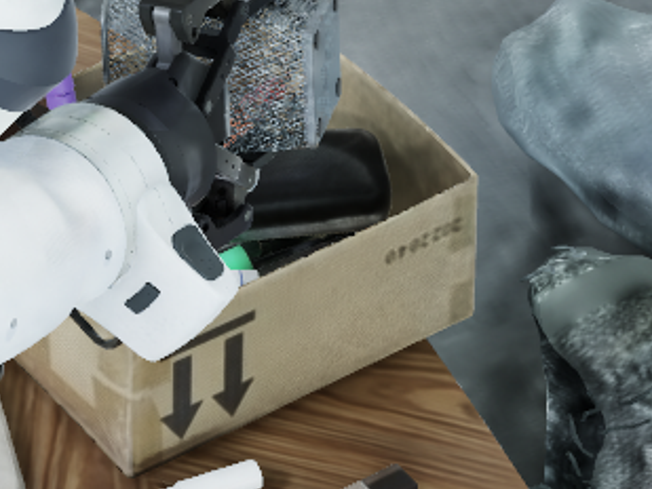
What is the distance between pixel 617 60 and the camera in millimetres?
3601

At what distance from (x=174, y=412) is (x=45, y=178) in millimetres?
338

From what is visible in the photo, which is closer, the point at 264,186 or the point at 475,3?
the point at 264,186

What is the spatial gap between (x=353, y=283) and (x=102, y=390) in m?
0.15

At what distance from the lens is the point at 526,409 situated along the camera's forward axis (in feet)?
11.23

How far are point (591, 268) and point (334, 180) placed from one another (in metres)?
0.68

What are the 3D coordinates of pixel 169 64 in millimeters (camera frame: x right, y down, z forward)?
(-78, -90, 2567)

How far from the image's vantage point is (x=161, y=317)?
2.51m

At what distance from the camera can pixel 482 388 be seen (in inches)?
135.41

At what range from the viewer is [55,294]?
242.1 centimetres

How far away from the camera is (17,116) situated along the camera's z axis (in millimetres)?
2416

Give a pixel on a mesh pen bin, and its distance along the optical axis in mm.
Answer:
[321, 57], 2641 mm

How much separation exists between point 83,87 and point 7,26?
0.51m

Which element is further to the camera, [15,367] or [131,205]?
[15,367]

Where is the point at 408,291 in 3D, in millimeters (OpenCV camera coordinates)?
(45, 26, 2820)

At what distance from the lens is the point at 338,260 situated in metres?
2.77

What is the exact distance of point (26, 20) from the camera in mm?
2365
